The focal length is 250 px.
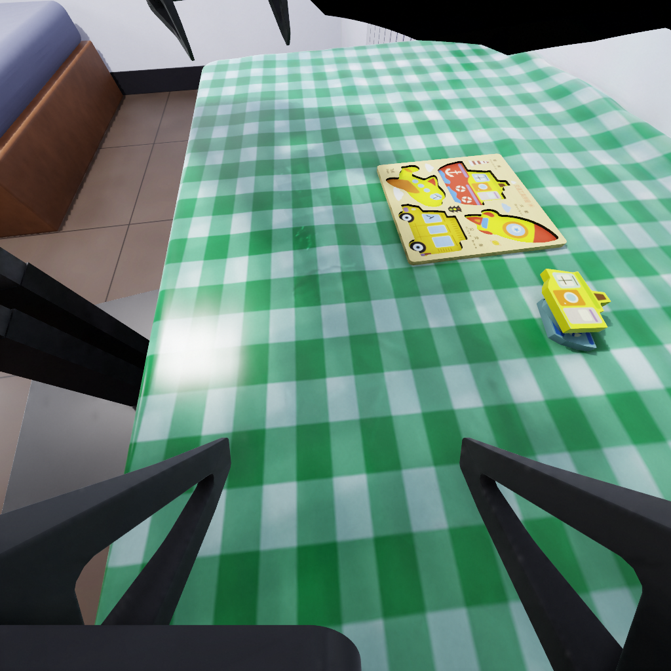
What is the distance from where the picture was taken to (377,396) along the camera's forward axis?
20.8cm

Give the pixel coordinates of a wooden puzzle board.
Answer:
[456, 191]

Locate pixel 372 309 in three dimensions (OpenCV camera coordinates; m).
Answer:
(0.037, -0.026, 0.246)

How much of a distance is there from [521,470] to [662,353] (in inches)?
10.88

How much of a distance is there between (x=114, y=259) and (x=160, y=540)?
4.938 ft

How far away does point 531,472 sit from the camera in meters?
0.070

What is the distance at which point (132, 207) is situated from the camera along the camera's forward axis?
1384 millimetres

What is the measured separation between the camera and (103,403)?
0.648 metres

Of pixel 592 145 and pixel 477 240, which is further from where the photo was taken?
pixel 592 145

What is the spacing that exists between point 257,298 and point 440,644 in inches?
11.04

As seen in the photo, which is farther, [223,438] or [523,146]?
[523,146]

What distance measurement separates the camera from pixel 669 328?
0.232 meters

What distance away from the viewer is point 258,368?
0.221 m

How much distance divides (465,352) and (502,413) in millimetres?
56

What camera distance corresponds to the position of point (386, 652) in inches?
5.59

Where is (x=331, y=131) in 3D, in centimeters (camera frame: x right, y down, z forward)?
(-0.6, -32.8, 40.0)

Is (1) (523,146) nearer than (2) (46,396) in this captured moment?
Yes

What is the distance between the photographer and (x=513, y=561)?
7.7 centimetres
